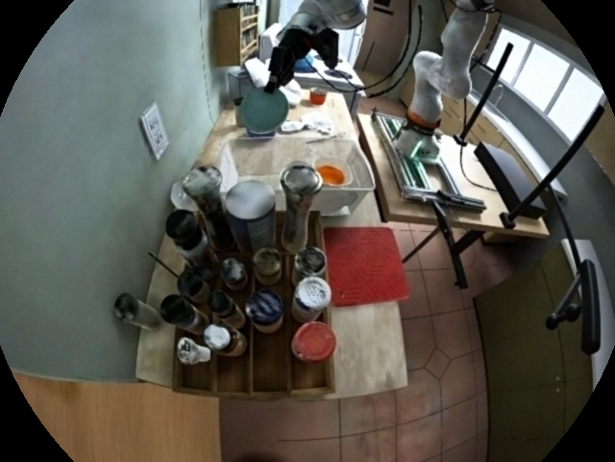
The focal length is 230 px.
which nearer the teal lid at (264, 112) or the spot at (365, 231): teal lid at (264, 112)
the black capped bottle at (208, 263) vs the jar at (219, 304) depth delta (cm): 10.8
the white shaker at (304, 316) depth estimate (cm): 34.8
